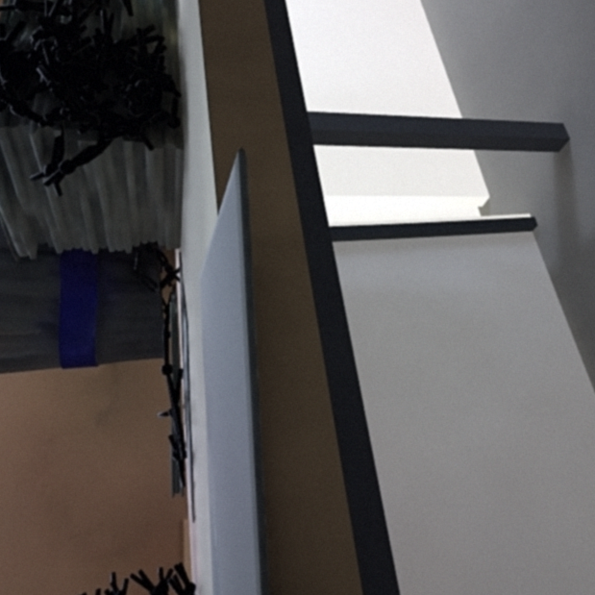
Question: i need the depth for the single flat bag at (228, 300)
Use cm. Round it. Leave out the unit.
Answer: 13

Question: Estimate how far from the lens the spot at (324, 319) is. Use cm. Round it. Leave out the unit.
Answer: 29

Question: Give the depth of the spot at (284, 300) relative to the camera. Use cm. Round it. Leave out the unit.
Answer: 17

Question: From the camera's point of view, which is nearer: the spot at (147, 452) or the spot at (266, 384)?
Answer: spot at (266, 384)

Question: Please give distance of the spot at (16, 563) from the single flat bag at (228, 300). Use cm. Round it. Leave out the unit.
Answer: 66

